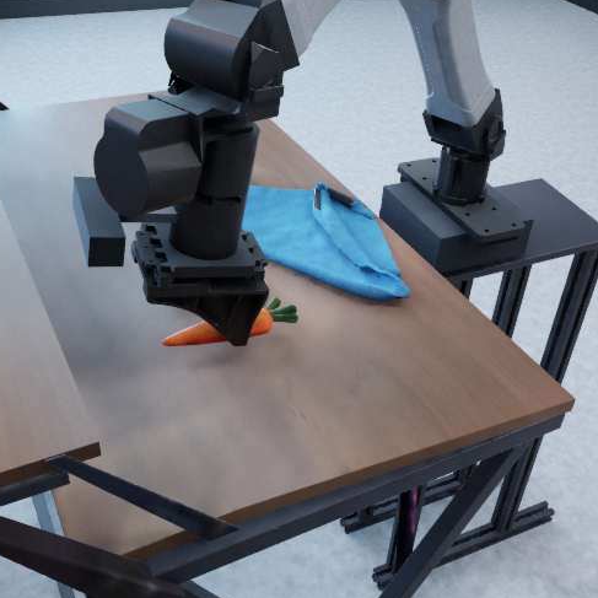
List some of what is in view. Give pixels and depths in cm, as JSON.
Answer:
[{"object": "blue cloth", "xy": [300, 220], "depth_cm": 89.6}, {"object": "orange toy carrot", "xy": [208, 333], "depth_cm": 67.7}]

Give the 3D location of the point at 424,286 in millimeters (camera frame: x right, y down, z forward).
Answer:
(135, -13, 811)

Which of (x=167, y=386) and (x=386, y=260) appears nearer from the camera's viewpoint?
(x=167, y=386)

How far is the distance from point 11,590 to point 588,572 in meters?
1.036

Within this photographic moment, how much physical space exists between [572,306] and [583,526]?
0.598 meters

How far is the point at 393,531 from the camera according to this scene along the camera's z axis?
1.294 meters

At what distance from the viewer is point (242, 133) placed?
562 mm

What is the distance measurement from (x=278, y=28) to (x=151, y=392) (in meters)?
0.320

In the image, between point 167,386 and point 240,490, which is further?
point 167,386

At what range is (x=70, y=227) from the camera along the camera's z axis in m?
0.872

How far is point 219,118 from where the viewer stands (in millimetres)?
559

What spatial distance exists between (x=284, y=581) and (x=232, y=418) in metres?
0.818

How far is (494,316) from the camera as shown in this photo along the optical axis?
4.221 feet

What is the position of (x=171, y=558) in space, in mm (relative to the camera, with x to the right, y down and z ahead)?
(-92, 187, 550)

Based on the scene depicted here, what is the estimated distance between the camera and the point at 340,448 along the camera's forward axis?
61.9 cm

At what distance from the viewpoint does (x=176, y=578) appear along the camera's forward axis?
1.805ft

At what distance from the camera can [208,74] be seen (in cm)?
52.6

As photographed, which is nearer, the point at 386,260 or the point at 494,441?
the point at 494,441
